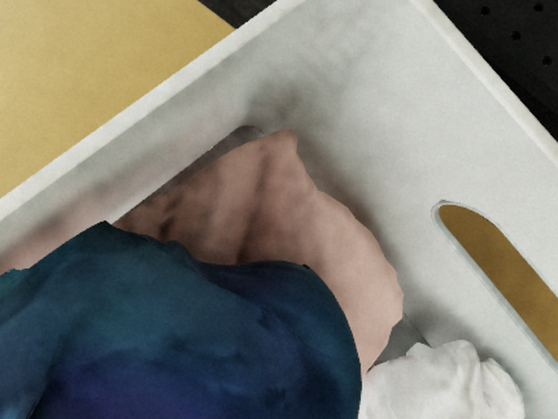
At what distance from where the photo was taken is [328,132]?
0.215 metres

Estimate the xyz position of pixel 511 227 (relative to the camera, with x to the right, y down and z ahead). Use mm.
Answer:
(74, 5, 175)

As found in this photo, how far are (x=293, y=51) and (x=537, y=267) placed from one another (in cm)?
11.9

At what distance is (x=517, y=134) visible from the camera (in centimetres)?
14.4

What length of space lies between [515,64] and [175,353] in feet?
0.954

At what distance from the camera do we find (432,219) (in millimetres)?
204

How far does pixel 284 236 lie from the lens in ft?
0.688

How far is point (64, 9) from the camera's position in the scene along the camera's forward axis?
0.791 feet

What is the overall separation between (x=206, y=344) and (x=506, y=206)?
4.47 inches

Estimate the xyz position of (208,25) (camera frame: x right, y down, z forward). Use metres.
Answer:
(-0.055, -0.129, 0.274)

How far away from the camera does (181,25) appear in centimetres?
26.7

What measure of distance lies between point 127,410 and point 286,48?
0.463 feet

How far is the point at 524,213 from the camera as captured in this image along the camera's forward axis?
166 mm

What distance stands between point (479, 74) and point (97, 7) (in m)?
0.234

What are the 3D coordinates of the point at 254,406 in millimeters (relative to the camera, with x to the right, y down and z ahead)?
(-12, 63, 136)

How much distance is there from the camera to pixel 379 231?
248mm

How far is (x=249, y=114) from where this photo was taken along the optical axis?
24.7 centimetres
